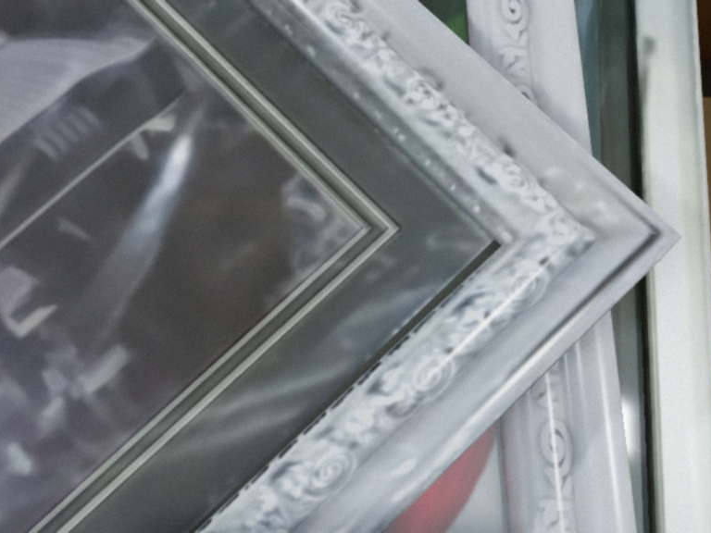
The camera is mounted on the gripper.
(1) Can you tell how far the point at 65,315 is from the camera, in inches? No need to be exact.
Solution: It's about 8 inches away.
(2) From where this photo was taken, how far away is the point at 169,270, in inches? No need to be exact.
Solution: Its depth is about 8 inches.
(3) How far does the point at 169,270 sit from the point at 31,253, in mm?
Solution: Roughly 37 millimeters.
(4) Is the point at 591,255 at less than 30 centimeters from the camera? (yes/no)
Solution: yes
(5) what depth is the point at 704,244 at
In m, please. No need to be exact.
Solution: Roughly 0.23 meters.
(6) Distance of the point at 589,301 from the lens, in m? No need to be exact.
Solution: Somewhere near 0.19 meters.
